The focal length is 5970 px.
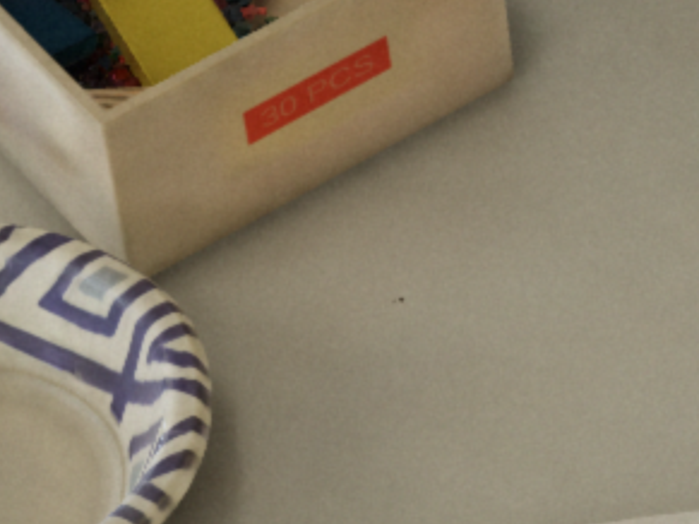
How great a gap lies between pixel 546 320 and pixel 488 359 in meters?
0.021

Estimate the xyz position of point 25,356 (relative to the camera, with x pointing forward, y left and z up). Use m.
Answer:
(1.644, 0.089, -0.026)

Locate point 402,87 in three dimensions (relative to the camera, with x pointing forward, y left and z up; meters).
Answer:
(1.689, -0.015, 0.049)

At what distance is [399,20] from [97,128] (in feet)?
0.322

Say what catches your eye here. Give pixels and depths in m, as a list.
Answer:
- wooden box [354,58]: 1.671 m
- colorful chips [239,13]: 1.732 m

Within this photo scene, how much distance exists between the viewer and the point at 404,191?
5.534 feet

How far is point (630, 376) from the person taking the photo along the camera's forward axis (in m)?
1.625

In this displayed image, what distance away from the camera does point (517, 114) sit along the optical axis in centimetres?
170.4

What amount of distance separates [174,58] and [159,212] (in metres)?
0.062

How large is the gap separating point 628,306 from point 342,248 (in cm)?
8.5

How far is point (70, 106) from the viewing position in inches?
64.63

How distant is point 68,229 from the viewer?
1690 millimetres

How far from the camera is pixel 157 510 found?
5.117 feet

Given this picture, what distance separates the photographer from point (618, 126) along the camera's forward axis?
169.6 cm

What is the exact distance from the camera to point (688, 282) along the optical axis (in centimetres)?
164.8
